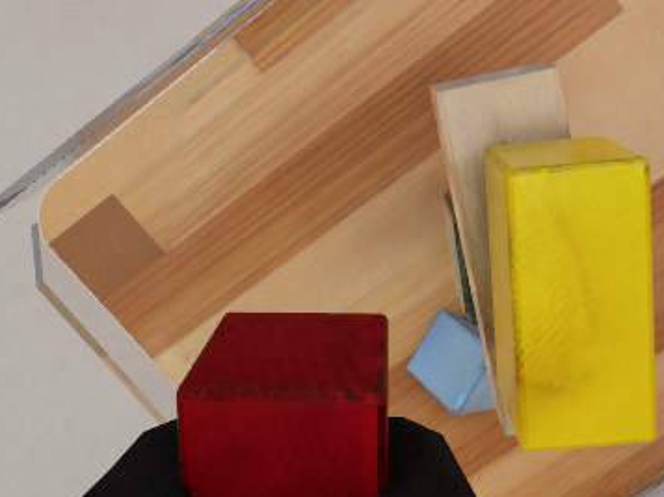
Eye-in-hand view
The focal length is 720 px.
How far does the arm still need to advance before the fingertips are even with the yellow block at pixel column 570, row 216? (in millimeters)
Approx. 26 millimeters
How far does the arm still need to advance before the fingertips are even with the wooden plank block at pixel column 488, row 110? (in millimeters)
Approx. 55 millimeters
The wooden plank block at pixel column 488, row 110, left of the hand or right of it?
Right
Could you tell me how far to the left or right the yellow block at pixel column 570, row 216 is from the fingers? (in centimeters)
5.1 centimeters to the right
